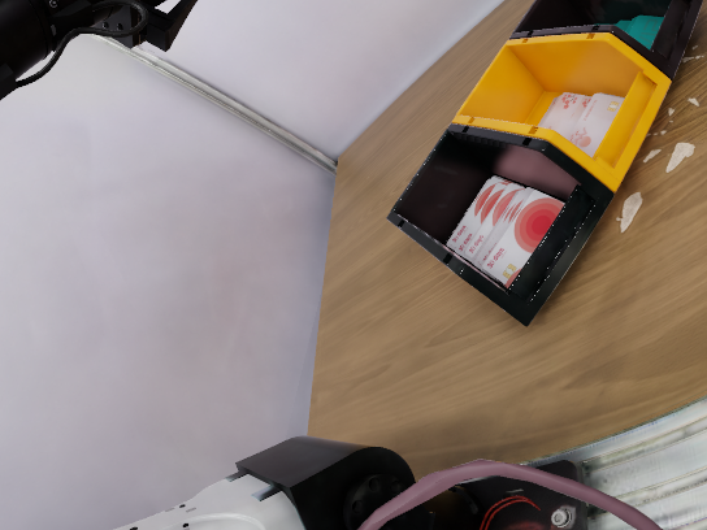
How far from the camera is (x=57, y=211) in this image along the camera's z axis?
450mm

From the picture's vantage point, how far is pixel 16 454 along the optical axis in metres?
0.283

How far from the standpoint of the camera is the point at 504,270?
1.023 feet

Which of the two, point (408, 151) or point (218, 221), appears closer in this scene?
point (408, 151)

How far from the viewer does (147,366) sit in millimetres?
448

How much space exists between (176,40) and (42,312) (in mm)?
606

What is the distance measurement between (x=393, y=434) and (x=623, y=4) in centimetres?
51.7

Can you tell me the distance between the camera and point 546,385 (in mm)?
252

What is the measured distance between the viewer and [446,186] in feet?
1.288

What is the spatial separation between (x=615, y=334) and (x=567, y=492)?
0.147 m

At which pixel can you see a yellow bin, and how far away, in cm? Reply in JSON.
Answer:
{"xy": [511, 96], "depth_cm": 37.3}

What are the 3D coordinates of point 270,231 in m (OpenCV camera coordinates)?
(-0.153, -0.062, 0.713)

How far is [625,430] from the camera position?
0.627 feet

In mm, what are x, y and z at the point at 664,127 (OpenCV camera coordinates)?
(262, -118, 242)

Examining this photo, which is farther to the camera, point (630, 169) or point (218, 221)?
point (218, 221)

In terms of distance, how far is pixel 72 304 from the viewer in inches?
16.29

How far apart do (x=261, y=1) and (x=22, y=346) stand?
0.699 m

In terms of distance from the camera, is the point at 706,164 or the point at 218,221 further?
the point at 218,221
